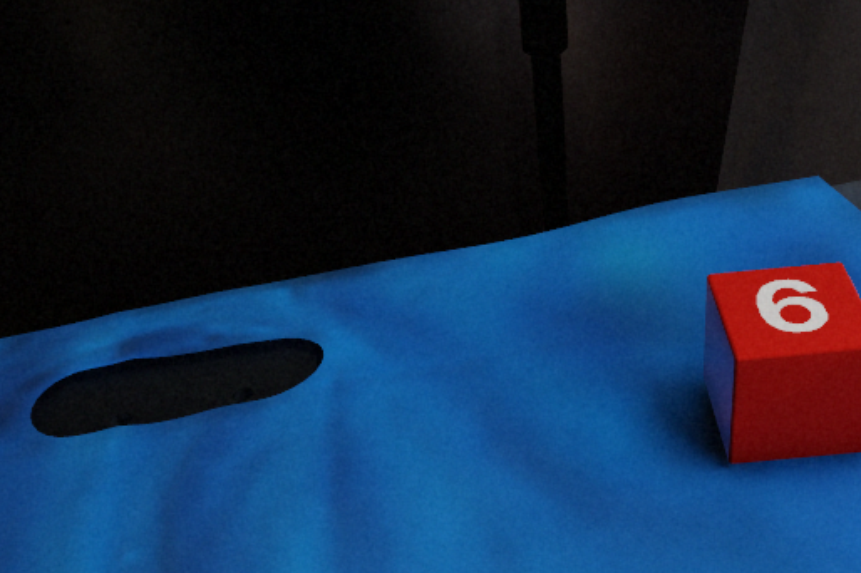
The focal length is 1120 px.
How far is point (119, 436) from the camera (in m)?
0.264
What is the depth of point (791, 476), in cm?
23.6
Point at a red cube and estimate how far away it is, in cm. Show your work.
Location: (781, 361)
Edges: (785, 266), (802, 457)
Apparent size = sqrt((802 - 785)^2 + (457 - 266)^2) = 192 px
True size: about 4.1 cm
Distance from the camera = focal length * true size / apparent size = 1120 * 4.1 / 192 = 23.9 cm
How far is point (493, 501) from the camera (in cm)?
23.8
